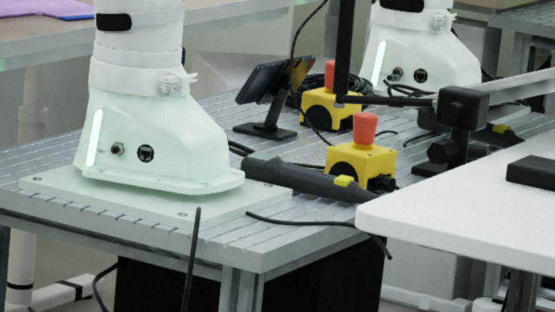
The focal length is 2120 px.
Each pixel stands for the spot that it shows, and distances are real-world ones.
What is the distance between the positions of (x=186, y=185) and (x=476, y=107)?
48.0 cm

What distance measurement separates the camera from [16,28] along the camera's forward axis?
116.32 inches

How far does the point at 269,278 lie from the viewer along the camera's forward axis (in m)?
2.615

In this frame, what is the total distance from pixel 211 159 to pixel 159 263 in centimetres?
14.7

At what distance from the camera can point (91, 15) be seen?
308.9 centimetres

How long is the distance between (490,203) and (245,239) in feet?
1.078

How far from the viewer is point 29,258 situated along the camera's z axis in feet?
14.375

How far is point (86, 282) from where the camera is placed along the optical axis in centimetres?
459.5

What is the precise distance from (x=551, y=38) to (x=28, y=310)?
123.6cm

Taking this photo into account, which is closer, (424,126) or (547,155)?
(547,155)

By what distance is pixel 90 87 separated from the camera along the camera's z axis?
8.938 ft

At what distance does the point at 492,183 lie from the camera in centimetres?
276.9

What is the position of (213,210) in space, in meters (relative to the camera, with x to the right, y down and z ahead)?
(-0.078, 0.067, 2.614)

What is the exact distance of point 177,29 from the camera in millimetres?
2683

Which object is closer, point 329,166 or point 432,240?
point 432,240

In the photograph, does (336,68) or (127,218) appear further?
(336,68)

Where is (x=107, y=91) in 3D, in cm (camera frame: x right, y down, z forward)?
(-21.5, -8.1, 267.7)
